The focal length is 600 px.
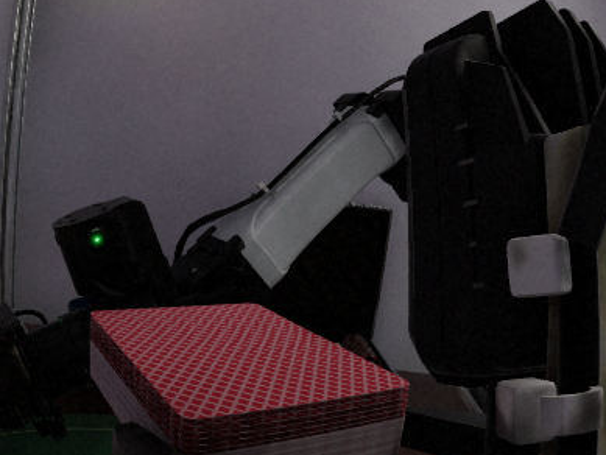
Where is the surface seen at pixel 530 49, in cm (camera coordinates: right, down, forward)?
(3.2, -2.5, 7.9)

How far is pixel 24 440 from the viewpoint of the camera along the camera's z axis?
1.620ft

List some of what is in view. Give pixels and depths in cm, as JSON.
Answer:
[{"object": "red backed playing cards", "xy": [346, 446], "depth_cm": 13.9}]

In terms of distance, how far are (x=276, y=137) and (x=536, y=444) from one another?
0.85m

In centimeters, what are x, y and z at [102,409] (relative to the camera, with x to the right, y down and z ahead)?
(-21.4, 19.5, 60.0)

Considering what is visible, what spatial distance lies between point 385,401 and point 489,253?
0.277 ft

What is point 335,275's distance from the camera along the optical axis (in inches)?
35.18

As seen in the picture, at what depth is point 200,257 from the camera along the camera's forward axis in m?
0.49

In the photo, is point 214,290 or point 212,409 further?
point 214,290

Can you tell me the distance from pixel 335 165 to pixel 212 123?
44.3 cm

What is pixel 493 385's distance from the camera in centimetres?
7.9

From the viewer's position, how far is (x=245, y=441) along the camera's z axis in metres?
0.12

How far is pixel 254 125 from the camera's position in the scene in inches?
35.68

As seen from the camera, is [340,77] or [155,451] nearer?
[155,451]

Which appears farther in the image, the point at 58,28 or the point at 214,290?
the point at 58,28

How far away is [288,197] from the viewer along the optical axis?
0.49m

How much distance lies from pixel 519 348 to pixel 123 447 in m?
0.09

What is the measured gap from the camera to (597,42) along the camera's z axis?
0.08 m
